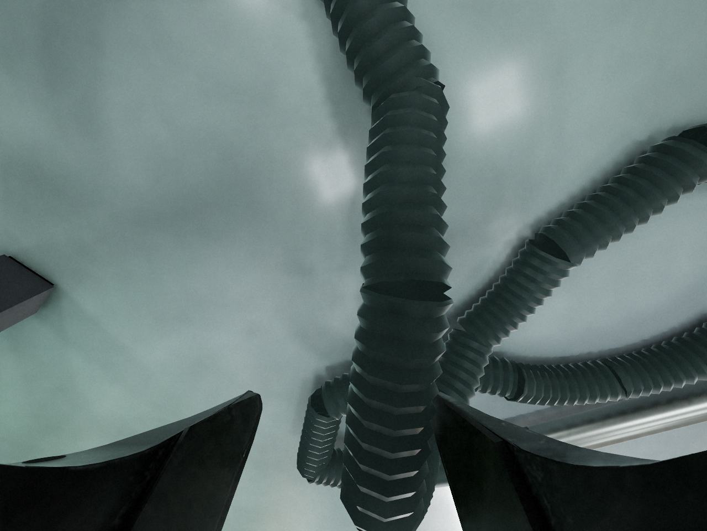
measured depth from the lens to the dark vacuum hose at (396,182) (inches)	4.1
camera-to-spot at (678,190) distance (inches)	6.4
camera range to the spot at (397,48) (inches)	4.5
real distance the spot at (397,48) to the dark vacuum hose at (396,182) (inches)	2.4
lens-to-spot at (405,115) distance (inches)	4.3
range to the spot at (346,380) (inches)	9.8
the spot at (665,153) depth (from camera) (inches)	6.5
